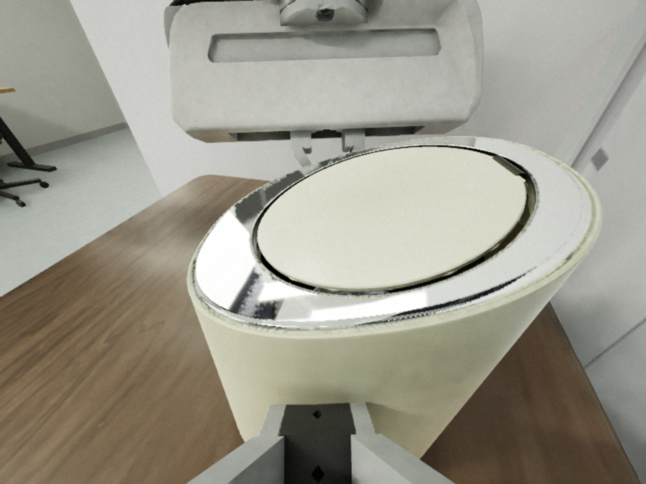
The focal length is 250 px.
In this image, the depth of the cream colored bin at x=400, y=375 is roughly 6.8 cm.
The depth of the point at x=264, y=367 is 7.5 cm.
Along the camera's viewing axis, the point at x=532, y=472 is 16.2 cm out.
